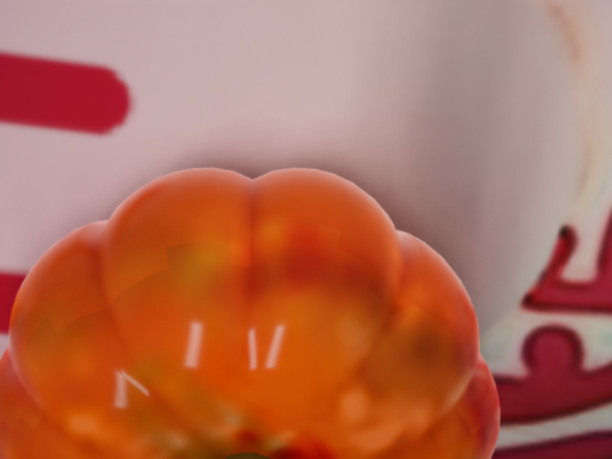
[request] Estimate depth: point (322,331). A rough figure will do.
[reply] Approximately 10 cm
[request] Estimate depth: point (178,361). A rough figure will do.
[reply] Approximately 10 cm
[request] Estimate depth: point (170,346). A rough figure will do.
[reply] Approximately 10 cm
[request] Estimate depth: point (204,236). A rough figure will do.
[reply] Approximately 10 cm
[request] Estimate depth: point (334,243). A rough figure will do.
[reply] Approximately 10 cm
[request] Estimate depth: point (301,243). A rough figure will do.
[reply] Approximately 10 cm
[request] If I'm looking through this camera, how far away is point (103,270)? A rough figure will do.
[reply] Approximately 10 cm
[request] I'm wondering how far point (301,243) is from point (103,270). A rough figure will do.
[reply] Approximately 3 cm
